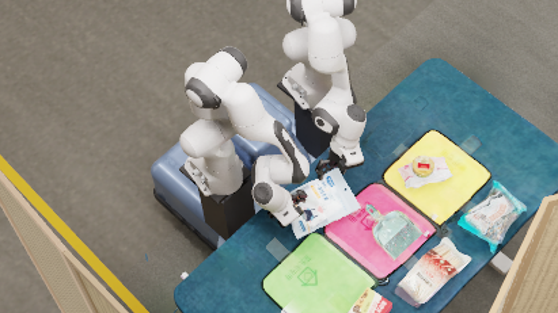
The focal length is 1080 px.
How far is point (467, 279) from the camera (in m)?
3.668
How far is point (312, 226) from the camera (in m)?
3.745
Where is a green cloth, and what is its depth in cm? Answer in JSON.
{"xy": [321, 283], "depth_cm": 368.1}
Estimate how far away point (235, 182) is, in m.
3.829
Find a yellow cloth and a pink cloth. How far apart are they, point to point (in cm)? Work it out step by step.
Yellow cloth: at (474, 176), depth ~ 384.7 cm
Pink cloth: at (355, 232), depth ~ 376.5 cm
Gap in the image plane ~ 47.3 cm
Depth gap = 384.7 - 376.5 = 8.2 cm
Distance = sqrt(gap in the image plane**2 + depth gap**2) = sqrt(47.3**2 + 8.2**2) = 48.0 cm
